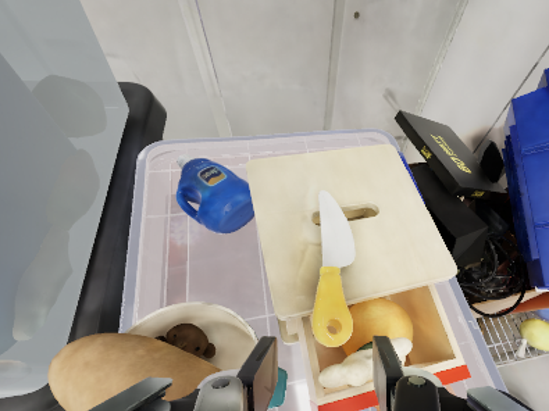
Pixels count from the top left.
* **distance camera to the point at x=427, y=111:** 1.25 m
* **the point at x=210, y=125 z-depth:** 1.34 m
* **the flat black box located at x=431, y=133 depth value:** 0.57 m
